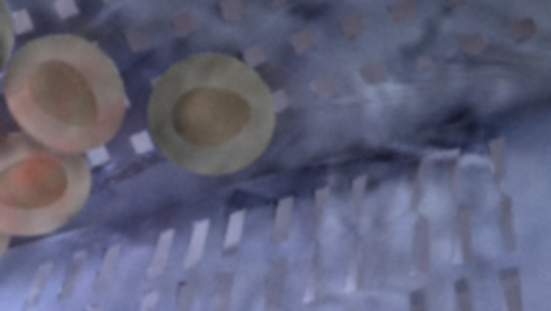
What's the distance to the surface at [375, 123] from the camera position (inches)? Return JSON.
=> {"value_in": 18.9}
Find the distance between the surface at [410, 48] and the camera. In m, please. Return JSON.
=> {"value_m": 0.459}
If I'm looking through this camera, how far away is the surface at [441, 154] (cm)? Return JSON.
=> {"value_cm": 46.2}
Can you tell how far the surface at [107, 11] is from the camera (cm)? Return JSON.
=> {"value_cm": 46.4}
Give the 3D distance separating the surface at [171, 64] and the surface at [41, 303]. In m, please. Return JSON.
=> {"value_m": 0.109}
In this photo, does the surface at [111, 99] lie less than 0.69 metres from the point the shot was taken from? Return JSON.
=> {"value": true}
